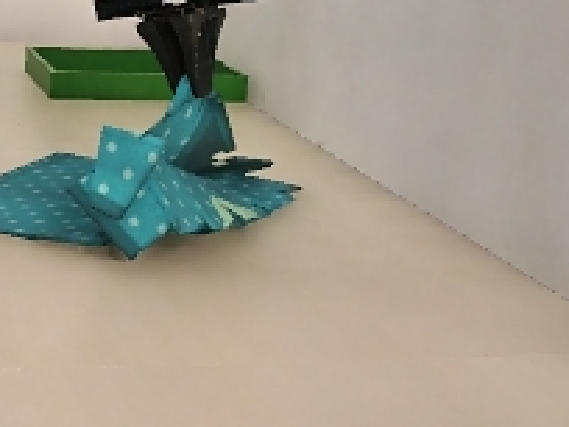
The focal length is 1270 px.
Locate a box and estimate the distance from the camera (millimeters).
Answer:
[135,68], 2013 millimeters

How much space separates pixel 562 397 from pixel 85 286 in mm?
373

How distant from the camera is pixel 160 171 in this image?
109.4cm

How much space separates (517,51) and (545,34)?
0.047 metres

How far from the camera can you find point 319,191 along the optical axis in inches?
55.01

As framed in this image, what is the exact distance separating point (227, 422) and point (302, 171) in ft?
2.313

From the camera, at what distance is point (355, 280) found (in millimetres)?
1106

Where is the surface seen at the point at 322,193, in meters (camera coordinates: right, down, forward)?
(0.039, -0.021, 1.386)

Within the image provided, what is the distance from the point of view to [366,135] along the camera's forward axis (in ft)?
4.884

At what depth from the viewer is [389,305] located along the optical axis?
105.1 cm

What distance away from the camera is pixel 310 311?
3.340 ft

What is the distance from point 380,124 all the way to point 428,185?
13.2cm

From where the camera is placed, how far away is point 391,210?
134.6 centimetres

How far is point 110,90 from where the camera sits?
1787 millimetres

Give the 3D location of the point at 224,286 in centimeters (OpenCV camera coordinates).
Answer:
(-5.0, 6.0, 105.6)
